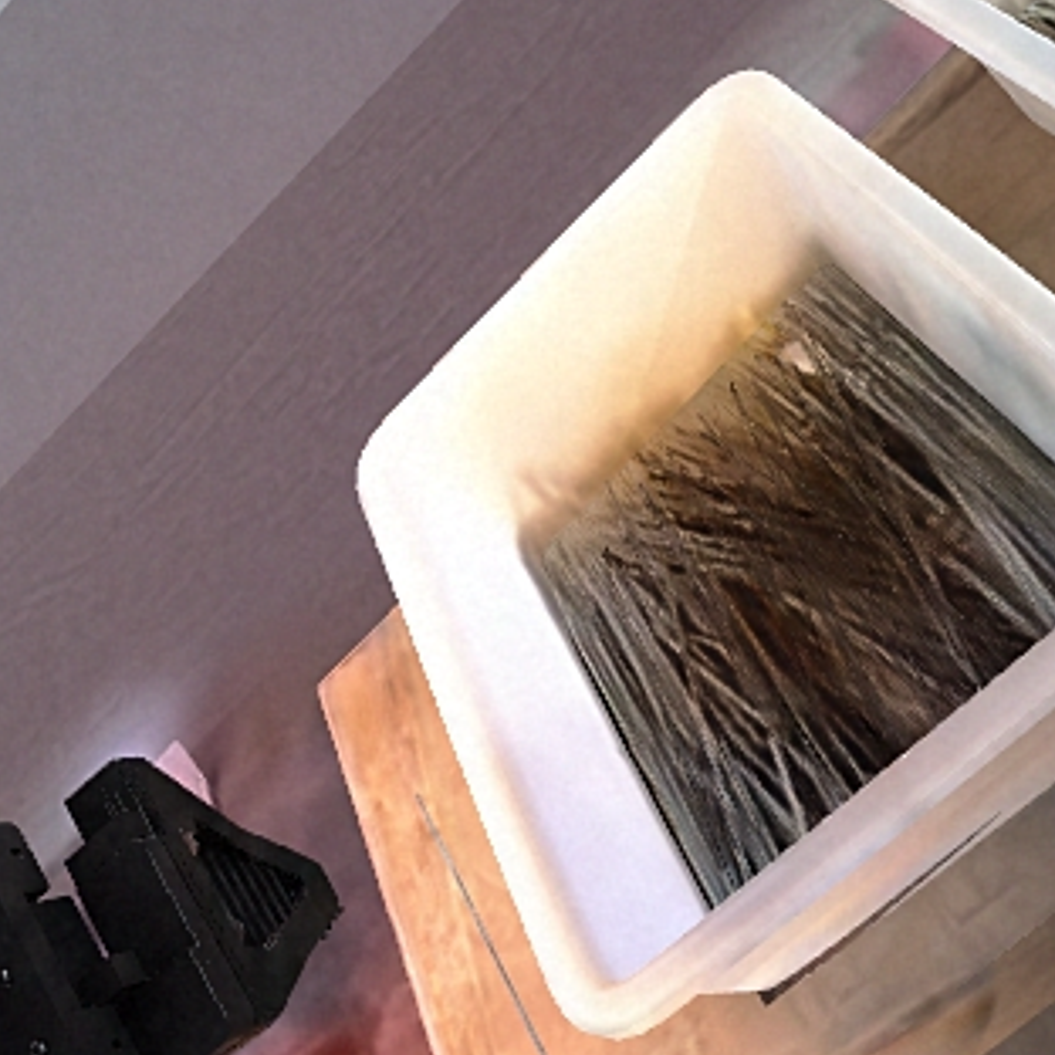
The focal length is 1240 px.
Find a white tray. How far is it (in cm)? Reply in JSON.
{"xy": [715, 278], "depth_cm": 71.8}
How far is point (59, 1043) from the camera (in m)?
0.24
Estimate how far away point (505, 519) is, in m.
0.77
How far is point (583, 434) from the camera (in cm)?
75.0
